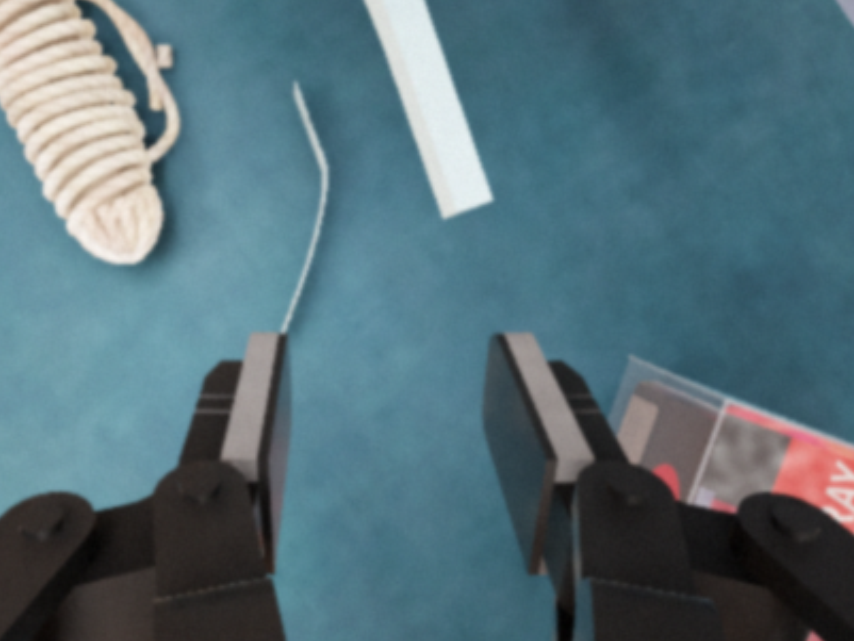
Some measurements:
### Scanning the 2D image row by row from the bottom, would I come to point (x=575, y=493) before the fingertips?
yes

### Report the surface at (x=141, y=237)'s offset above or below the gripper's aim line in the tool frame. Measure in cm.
down 2.4

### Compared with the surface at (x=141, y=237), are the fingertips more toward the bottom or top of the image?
bottom

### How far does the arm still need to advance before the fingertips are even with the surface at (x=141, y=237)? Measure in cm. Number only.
12.5

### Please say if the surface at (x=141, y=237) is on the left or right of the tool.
left

